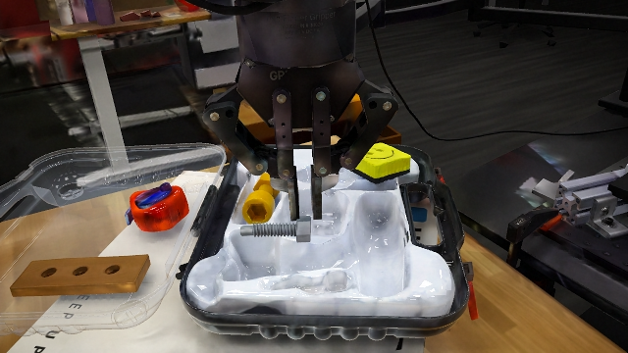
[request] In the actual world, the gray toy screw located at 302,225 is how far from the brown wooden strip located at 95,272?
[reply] 217 millimeters
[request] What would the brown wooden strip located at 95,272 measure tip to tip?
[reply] 121 millimeters
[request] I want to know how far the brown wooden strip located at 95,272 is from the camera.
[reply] 472 millimeters
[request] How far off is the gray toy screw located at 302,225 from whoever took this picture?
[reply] 382 millimeters
